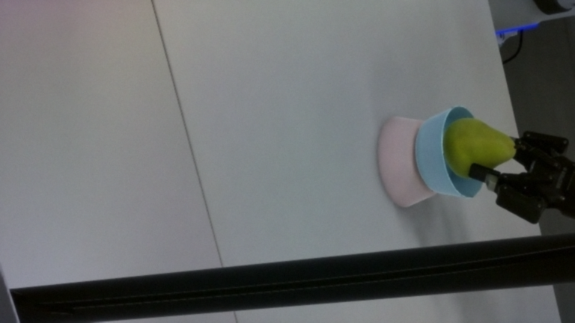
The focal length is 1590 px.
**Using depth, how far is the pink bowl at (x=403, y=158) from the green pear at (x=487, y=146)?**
0.11 m.

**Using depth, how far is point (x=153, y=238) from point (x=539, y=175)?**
0.58 m.

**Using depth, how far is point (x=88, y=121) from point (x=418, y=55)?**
0.70 m.

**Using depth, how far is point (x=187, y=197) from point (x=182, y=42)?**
0.17 m.

